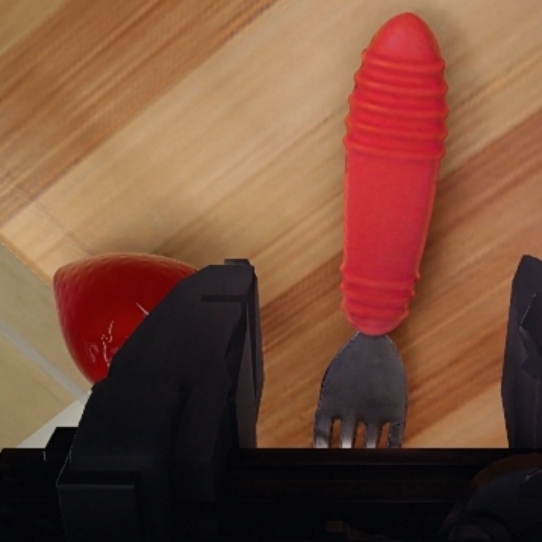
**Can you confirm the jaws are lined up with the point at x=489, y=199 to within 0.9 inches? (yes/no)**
no

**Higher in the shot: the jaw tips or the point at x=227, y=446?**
the jaw tips

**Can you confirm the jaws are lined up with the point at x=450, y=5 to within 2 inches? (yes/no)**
yes

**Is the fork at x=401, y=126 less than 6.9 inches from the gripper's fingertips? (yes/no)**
yes

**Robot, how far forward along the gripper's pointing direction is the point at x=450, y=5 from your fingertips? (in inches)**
3.7 inches

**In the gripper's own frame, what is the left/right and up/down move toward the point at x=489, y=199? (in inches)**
right: 1.0 inches, then down: 0.8 inches

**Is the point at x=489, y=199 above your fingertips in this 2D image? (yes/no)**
yes

